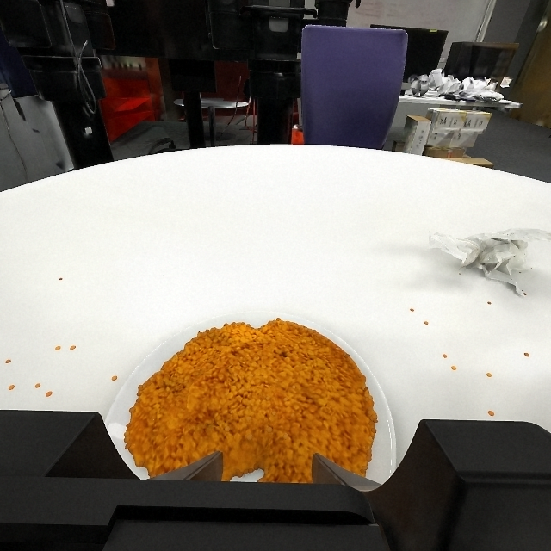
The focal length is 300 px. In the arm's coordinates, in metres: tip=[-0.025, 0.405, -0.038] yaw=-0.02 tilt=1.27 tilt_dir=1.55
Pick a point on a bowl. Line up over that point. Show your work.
Bowl: at (386, 443)
Where the gripper would land: (266, 496)
Gap right in the image ≈ 0.073 m
Gap up in the image ≈ 0.026 m
Image right, in the arm's axes = (cos(yaw), sin(yaw)) = (cos(-0.02), sin(-0.02)) = (1.000, -0.020)
Image up, in the arm's axes = (-sin(yaw), cos(yaw)) = (0.020, 1.000)
Move = gap right × image right + gap up × image up = 0.073 × (1.000, -0.020) + 0.026 × (0.020, 1.000) = (0.074, 0.025) m
Target = tip + move = (-0.025, 0.405) + (0.074, 0.025) = (0.049, 0.430) m
Distance to move = √(0.074² + 0.025²) = 0.078 m
Lined up already (within 0.02 m)? 0.078 ≥ 0.02, so no
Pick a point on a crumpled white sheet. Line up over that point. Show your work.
Crumpled white sheet: at (477, 250)
Where the gripper would land: (266, 496)
Gap right in the image ≈ 0.249 m
Gap up in the image ≈ 0.255 m
Image right, in the arm's axes = (cos(yaw), sin(yaw)) = (cos(-0.02), sin(-0.02)) = (1.000, -0.020)
Image up, in the arm's axes = (-sin(yaw), cos(yaw)) = (0.020, 1.000)
Move = gap right × image right + gap up × image up = 0.249 × (1.000, -0.020) + 0.255 × (0.020, 1.000) = (0.254, 0.250) m
Target = tip + move = (-0.025, 0.405) + (0.254, 0.250) = (0.229, 0.655) m
Distance to move = √(0.254² + 0.250²) = 0.356 m
Lined up already (within 0.02 m)? 0.356 ≥ 0.02, so no
